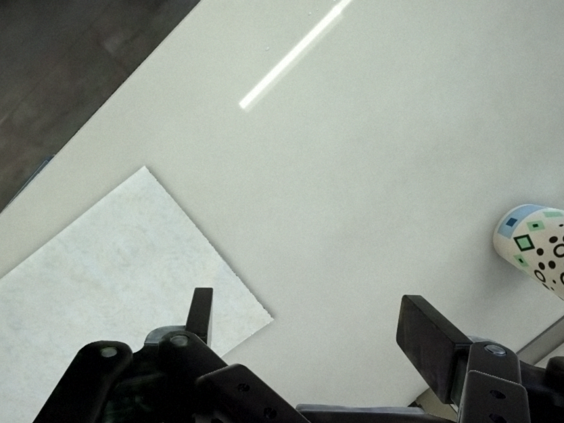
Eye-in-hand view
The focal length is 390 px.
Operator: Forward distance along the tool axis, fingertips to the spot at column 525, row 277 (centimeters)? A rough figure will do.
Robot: 21 cm.
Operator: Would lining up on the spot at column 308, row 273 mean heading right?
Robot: Yes.
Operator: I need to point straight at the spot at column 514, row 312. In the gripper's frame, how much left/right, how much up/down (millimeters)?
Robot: Right by 265 mm; down by 117 mm.
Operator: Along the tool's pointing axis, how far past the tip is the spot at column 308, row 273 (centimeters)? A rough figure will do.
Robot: 18 cm.
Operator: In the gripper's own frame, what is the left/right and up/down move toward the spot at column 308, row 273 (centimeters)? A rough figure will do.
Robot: Right by 4 cm; down by 6 cm.
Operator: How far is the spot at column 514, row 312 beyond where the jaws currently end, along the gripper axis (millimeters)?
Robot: 216 mm.
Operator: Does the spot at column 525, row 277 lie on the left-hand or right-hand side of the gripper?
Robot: Right.
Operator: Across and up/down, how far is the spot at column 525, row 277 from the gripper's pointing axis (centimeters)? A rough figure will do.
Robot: Right by 27 cm; down by 8 cm.
